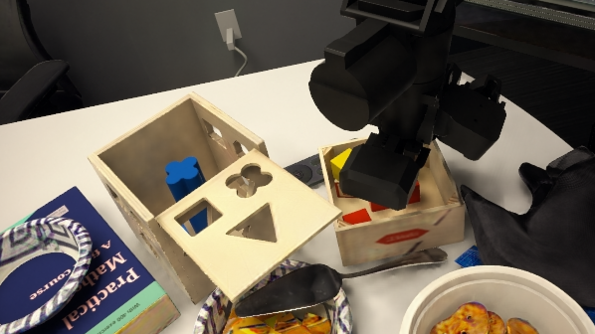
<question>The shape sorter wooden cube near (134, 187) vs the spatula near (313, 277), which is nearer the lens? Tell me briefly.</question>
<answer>Closer: the spatula</answer>
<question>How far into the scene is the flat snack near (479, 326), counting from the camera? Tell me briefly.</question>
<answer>Somewhere near 478 mm.</answer>
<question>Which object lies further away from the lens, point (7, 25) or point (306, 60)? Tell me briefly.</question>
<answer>Point (306, 60).</answer>
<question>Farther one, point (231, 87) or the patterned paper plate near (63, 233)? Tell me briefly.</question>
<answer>The more distant is point (231, 87).</answer>
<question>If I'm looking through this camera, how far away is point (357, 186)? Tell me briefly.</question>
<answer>The camera is 476 mm from point (357, 186).</answer>
